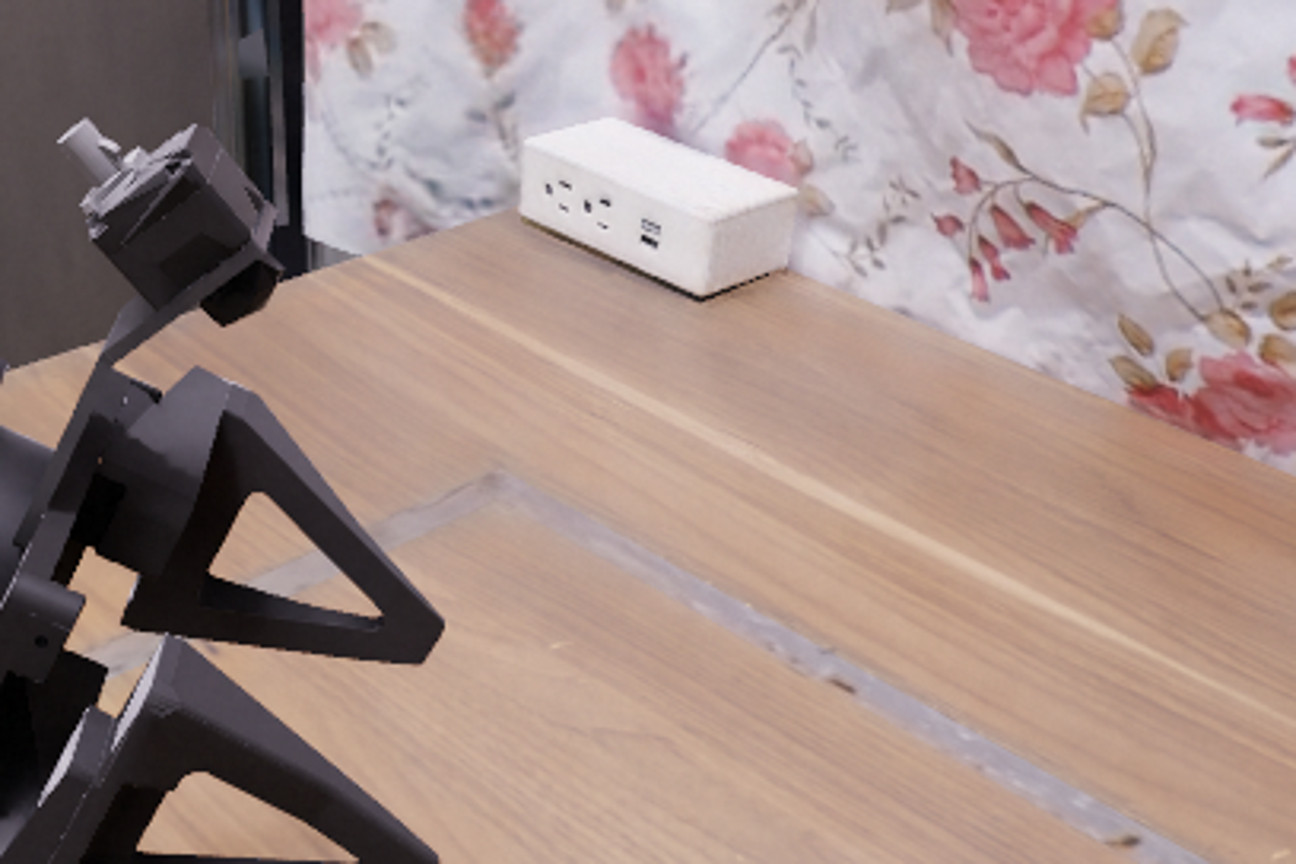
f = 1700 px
What's the biggest dimension of the white power socket box, in centimeters? Reply in plain English.
Answer:
I'd put the white power socket box at 15.7 cm.
